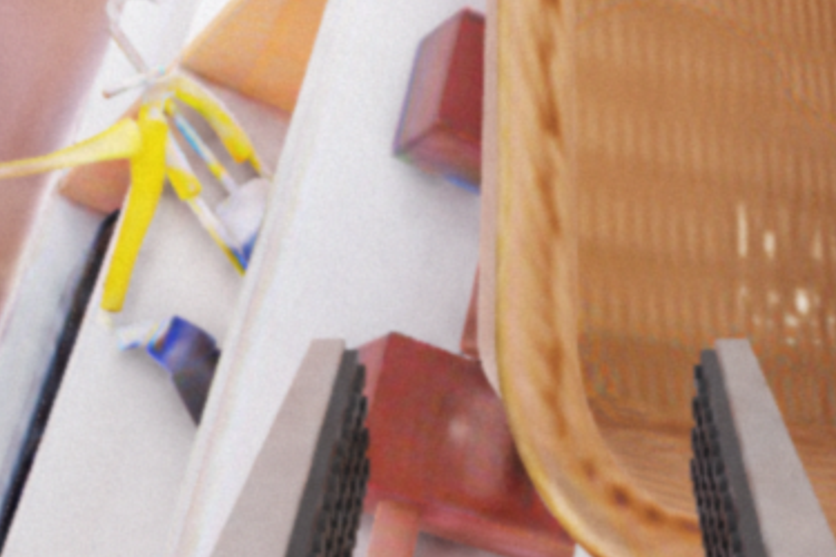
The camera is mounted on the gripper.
fingers to the spot at pixel [830, 152] forward along the gripper's axis - 17.4 cm.
hand lateral shift for the spot at pixel [830, 152] - Right 7.5 cm.
